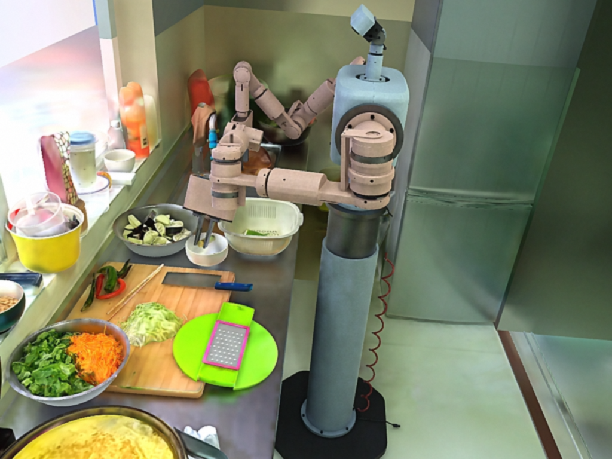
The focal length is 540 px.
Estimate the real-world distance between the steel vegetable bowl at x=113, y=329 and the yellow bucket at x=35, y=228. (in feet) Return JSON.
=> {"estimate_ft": 1.0}
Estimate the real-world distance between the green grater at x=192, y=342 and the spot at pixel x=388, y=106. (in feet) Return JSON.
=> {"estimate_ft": 2.4}
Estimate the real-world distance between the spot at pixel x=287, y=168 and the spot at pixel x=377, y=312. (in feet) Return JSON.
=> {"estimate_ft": 2.9}
